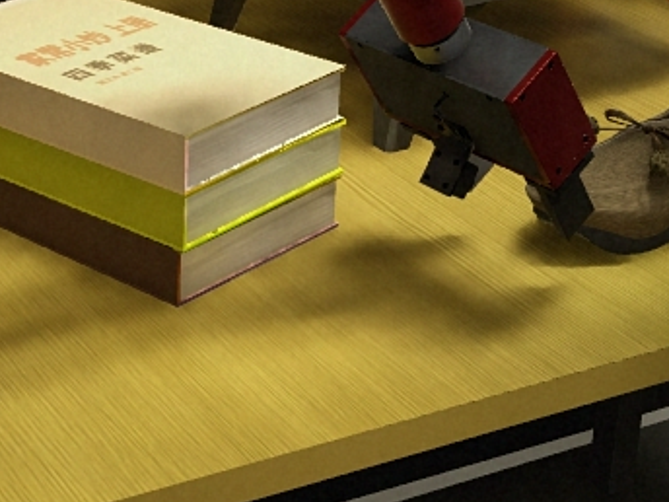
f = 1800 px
The real-world distance between pixel x=84, y=82 and the dark book at x=302, y=220 is approximately 0.6 feet.
The cream book at x=90, y=74 lies at roughly 3.9 feet from the camera.
The segment joining the yellow green book at x=18, y=166 and the cream book at x=90, y=74 has a length of 0.3 feet.
The distance separating pixel x=522, y=144 and pixel x=269, y=242 is roughly 0.7 feet.
The distance of pixel x=131, y=30 from pixel x=646, y=185 is about 1.2 feet.
The photo places pixel x=668, y=178 at a depth of 4.1 feet.
Looking through the camera, the yellow green book at x=18, y=166 is about 4.0 feet away.
In camera coordinates, the dark book at x=302, y=220 has a depth of 4.1 feet.
